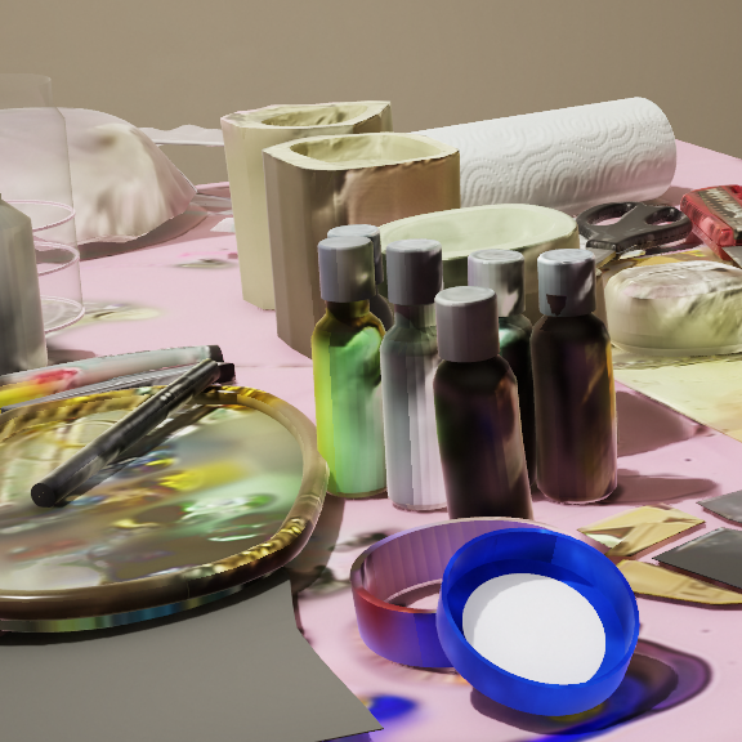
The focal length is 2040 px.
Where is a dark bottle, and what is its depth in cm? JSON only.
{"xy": [478, 436], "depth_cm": 66.2}
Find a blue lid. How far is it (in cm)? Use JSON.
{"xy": [580, 630], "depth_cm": 59.3}
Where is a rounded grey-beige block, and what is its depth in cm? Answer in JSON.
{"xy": [644, 299], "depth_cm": 90.5}
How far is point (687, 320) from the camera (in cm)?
90.8
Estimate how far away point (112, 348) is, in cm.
97.3
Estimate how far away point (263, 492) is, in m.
0.737
